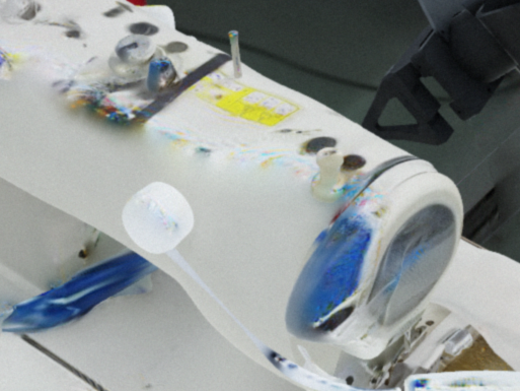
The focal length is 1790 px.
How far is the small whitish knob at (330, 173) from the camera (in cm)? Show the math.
True size ≈ 3.4 cm
Edge pixels: (325, 203), (336, 148)
Size in pixels = √((336 − 325)² + (203 − 148)²) = 56 px
Distance from the camera = focal length × true size / size in pixels = 1790 × 3.4 / 56 = 108.7 cm
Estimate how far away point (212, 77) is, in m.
1.197
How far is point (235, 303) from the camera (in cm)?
113.2
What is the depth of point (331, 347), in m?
1.155
